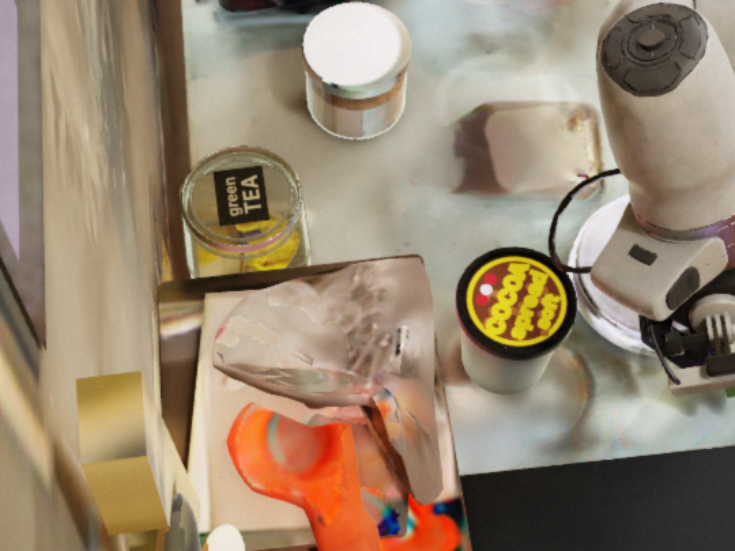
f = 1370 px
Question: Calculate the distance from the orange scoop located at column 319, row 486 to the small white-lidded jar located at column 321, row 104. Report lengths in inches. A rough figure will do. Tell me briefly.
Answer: Close to 16 inches.

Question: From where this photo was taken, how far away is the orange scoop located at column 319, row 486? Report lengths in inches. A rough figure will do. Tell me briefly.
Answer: Estimated at 38 inches.

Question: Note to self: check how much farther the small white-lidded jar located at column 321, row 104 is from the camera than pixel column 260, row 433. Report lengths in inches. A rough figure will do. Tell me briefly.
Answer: Approximately 10 inches.

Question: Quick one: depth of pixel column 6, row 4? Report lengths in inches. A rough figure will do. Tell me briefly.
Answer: Around 21 inches.

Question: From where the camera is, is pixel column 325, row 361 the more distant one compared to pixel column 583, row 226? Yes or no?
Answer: No

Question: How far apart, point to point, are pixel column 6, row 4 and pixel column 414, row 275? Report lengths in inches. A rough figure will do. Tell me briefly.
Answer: Roughly 21 inches.

